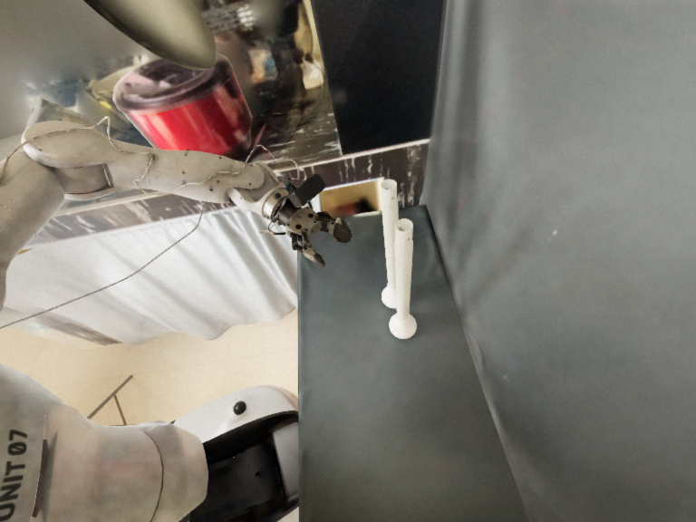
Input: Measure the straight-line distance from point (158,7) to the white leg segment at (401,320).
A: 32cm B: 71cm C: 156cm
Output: B
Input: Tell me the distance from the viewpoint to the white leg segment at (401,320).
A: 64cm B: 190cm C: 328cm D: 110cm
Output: A
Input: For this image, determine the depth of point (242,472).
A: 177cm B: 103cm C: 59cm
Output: B
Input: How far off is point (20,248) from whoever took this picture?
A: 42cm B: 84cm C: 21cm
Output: A
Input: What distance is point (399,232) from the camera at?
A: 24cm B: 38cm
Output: B
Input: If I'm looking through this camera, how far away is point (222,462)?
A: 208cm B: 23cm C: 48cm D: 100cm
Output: D
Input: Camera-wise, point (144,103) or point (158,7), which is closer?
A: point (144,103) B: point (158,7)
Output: B
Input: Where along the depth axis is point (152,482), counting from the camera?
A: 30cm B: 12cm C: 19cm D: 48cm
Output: D
